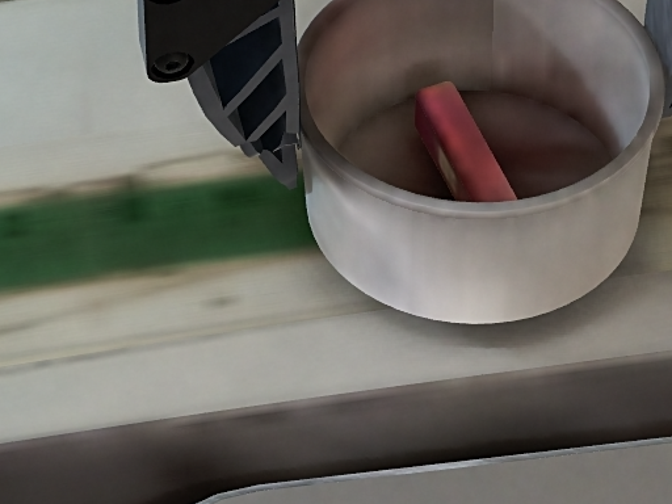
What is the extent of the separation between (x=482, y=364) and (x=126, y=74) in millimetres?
96

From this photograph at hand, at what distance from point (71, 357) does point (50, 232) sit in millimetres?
29

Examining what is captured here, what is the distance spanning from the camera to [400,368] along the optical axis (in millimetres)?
431

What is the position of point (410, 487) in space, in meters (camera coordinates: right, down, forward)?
(0.012, 0.039, 0.430)

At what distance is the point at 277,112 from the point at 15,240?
72 millimetres

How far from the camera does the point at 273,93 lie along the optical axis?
0.401 m

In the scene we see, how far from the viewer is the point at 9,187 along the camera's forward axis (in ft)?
1.513

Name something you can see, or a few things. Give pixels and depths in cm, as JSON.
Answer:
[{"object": "small red-pink bar", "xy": [465, 154], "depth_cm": 43.5}]

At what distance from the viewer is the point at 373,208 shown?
41.2 cm

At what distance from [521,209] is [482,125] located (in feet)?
0.181

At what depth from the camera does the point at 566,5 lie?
17.43 inches

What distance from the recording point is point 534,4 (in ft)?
1.464

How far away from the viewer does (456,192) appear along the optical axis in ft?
1.439

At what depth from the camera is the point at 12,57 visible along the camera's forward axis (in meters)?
0.484

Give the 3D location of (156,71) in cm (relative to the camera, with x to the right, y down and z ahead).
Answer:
(-2.6, -2.6, 37.6)
